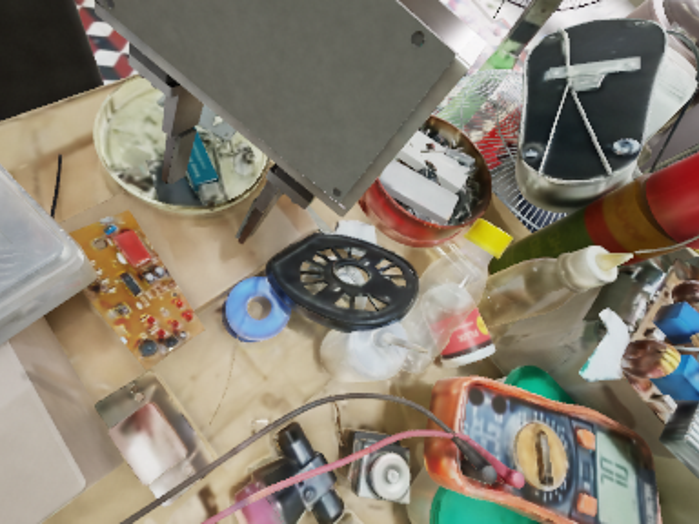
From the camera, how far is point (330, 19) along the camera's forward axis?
0.403 feet

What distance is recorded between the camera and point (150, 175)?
0.293 m

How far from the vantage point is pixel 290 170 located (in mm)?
168

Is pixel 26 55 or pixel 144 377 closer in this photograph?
pixel 144 377

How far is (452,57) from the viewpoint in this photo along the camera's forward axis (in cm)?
11.7

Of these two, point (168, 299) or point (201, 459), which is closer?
point (201, 459)

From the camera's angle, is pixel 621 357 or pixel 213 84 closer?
pixel 213 84

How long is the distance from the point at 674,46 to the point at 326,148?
3.352ft

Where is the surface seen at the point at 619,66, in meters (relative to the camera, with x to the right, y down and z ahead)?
(0.257, -0.188, 0.362)

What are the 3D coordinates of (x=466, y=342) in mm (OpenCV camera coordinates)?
(104, 73, 330)

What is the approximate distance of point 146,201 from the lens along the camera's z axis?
275 mm

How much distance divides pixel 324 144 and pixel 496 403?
0.691 feet

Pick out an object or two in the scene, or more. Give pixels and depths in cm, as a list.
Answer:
- white blocks (452, 175): 40.6 cm
- brown circuit board (141, 326): 25.2 cm

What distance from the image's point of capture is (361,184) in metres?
0.158

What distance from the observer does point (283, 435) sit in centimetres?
26.8

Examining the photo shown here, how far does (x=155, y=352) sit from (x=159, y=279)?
0.187 feet

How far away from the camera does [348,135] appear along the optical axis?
14.6 centimetres

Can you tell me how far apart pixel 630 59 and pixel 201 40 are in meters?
0.409
